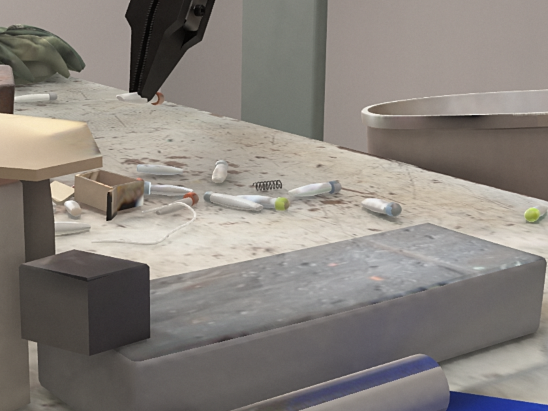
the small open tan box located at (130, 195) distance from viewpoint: 0.507 meters
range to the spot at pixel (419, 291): 0.331 meters
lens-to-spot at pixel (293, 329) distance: 0.304 meters
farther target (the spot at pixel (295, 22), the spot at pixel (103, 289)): the spot at pixel (295, 22)
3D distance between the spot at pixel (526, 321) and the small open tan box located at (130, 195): 0.205 meters
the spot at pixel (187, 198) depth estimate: 0.518 meters
